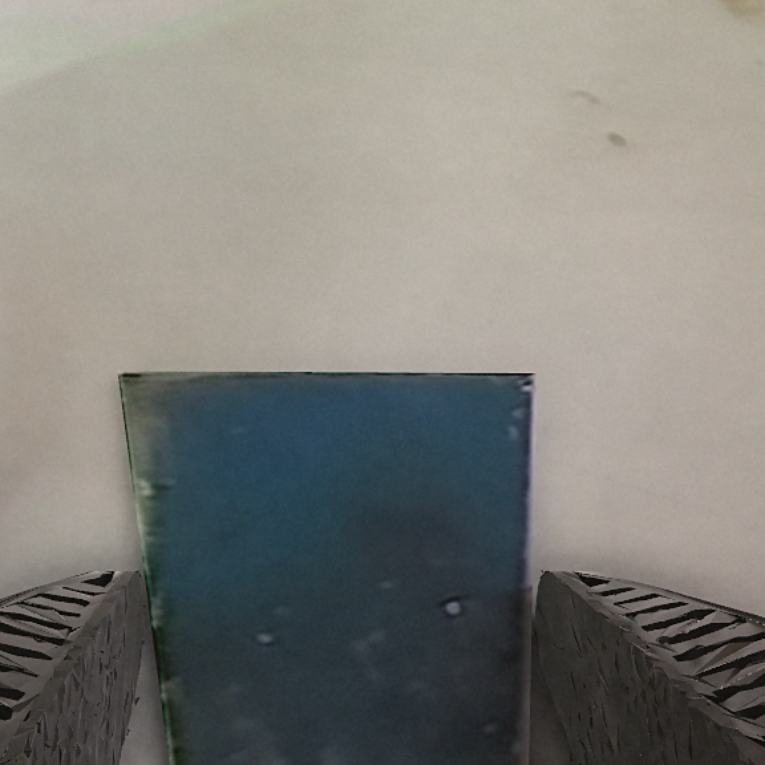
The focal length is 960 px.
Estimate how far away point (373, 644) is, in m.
0.111
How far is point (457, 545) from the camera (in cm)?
11.8
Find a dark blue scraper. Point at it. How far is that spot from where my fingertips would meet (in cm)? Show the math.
Where the fingertips would meet: at (338, 595), depth ≈ 11.5 cm
Dark blue scraper: at (307, 604), depth ≈ 11.3 cm
Forward = object depth − fingertip depth = 11.3 − 11.5 = -0.2 cm
Right of the fingertips ≈ -0.4 cm
Down from the fingertips ≈ 0.1 cm
Total distance = √(forward² + right² + down²) = √((-0.2)² + (-0.4)² + 0.1²) = 0.5 cm
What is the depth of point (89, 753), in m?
0.086
